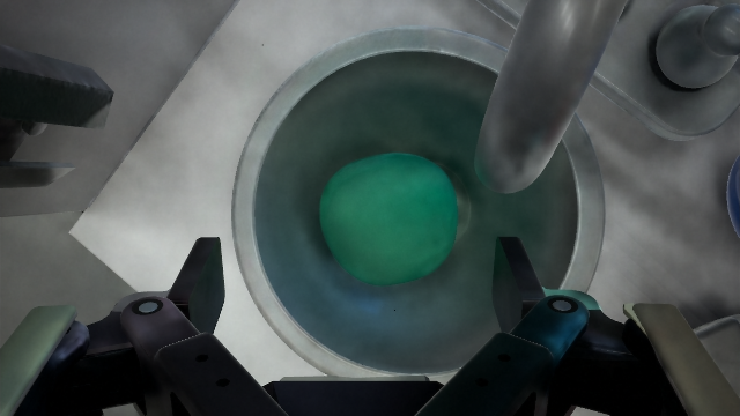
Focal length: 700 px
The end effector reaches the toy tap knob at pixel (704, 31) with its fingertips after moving 11 centimetres right, 6 centimetres up and 5 centimetres forward.
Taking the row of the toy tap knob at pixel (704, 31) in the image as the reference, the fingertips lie below it.
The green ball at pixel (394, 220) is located 10 centimetres from the end effector's fingertips.
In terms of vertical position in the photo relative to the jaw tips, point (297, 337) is further down.
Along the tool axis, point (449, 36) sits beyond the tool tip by 12 centimetres.
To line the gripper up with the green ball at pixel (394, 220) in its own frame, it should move 1 centimetre right and 3 centimetres down.
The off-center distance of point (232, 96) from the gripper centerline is 6 centimetres left.
